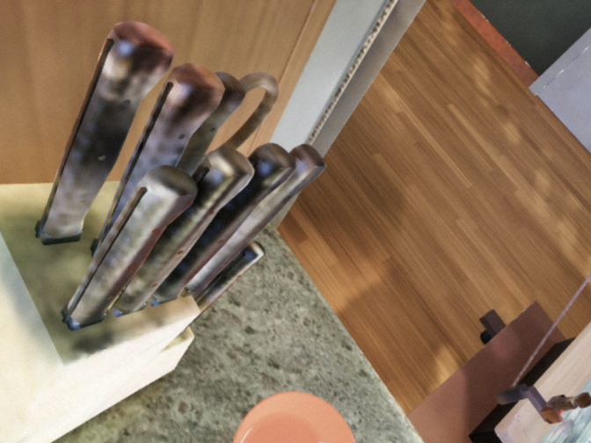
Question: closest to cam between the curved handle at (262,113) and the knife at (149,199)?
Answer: Going with the knife.

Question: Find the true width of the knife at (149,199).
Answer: I'd say 0.8 inches.

